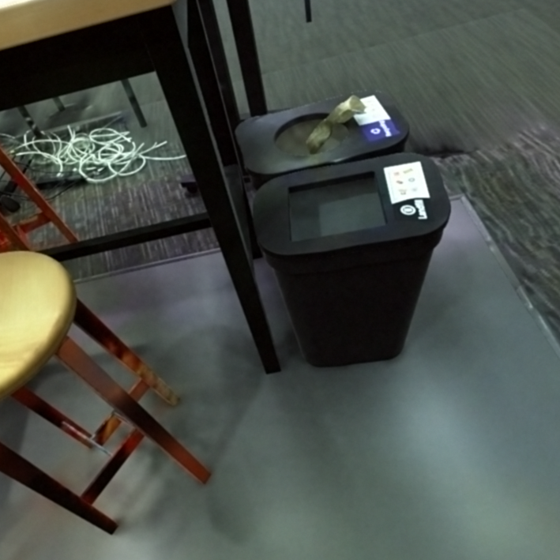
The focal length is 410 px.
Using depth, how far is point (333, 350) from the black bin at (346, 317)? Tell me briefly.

About 156 millimeters apart.

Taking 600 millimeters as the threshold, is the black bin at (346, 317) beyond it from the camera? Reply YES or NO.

YES

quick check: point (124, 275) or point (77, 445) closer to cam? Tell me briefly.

I'd say point (77, 445).

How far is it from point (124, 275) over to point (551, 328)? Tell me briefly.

Roughly 1495 millimeters.

